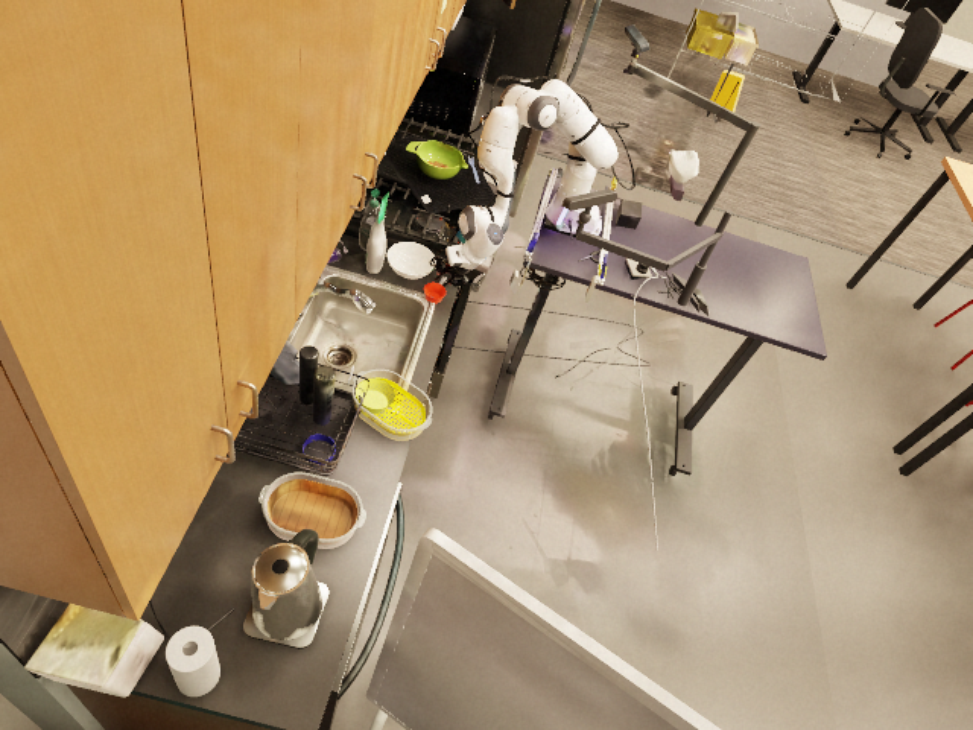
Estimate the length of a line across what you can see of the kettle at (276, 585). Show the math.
Actual size ≈ 15.1 cm
Edges: (251, 587), (317, 583)
Size in the image = √((317 − 251)² + (587 − 583)²) = 66 px
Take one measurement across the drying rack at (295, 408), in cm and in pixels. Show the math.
Actual size ≈ 28.9 cm
Edges: (282, 463), (322, 365)
Size in the image = √((322 − 282)² + (463 − 365)²) = 106 px
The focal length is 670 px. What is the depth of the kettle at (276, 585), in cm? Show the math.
Depth = focal length × actual size ÷ size in the image = 670 × 15.1 ÷ 66 = 153.3 cm
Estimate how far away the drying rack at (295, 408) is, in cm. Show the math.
Depth = focal length × actual size ÷ size in the image = 670 × 28.9 ÷ 106 = 182.7 cm
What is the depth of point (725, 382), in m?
3.003
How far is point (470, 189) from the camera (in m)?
2.700
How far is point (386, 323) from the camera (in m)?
2.453
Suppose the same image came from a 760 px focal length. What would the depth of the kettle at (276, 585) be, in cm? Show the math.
Depth = focal length × actual size ÷ size in the image = 760 × 15.1 ÷ 66 = 173.9 cm
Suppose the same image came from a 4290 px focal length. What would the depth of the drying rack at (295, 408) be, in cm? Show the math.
Depth = focal length × actual size ÷ size in the image = 4290 × 28.9 ÷ 106 = 1169.6 cm
